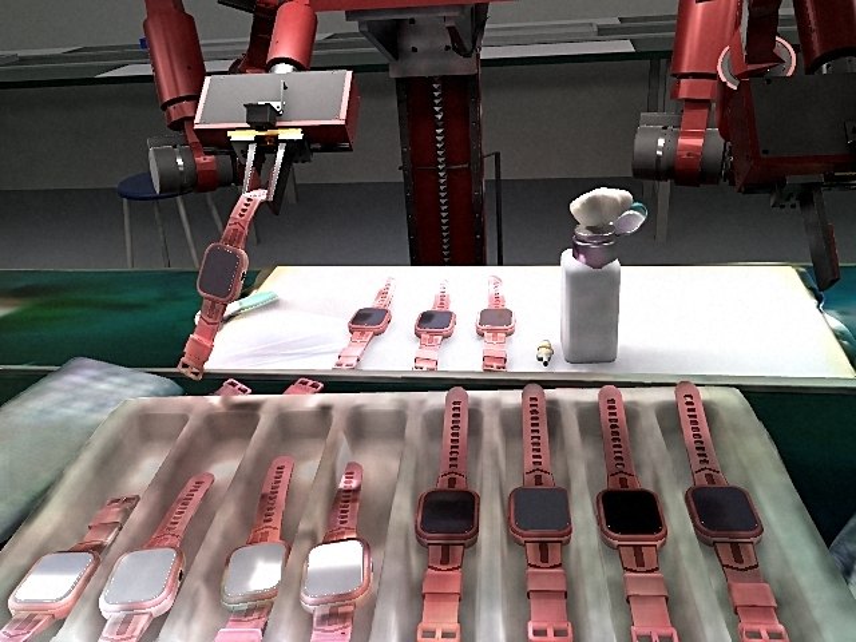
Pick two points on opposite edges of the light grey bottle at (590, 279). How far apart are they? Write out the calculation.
Real size ≈ 5.9 cm
Edge pixels: (560, 273), (620, 286)
Size in the image = √((620 - 560)² + (286 - 273)²) = 61 px
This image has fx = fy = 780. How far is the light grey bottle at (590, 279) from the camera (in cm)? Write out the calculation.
Distance = focal length · real size / size in the image = 780 · 5.9 / 61 = 75.4 cm
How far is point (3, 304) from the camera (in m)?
1.05
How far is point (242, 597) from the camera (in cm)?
48.0
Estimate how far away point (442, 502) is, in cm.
54.7
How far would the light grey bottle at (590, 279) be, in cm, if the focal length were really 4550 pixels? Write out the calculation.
Distance = focal length · real size / size in the image = 4550 · 5.9 / 61 = 440.1 cm
